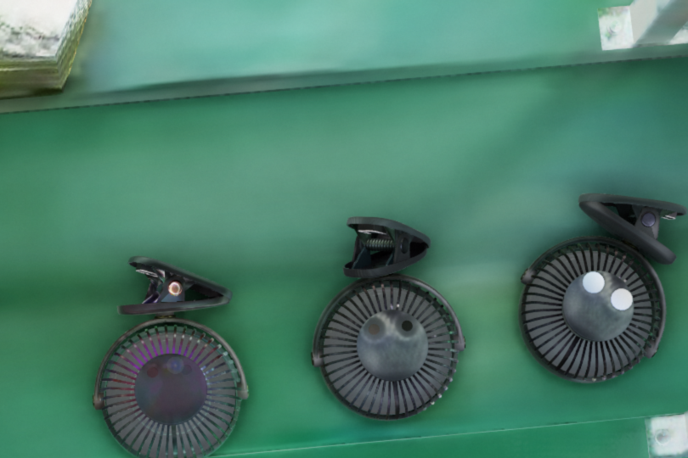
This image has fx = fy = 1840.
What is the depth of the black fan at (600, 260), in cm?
193.6
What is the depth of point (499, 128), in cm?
200.5
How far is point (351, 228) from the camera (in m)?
1.986
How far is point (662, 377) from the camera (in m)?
1.985
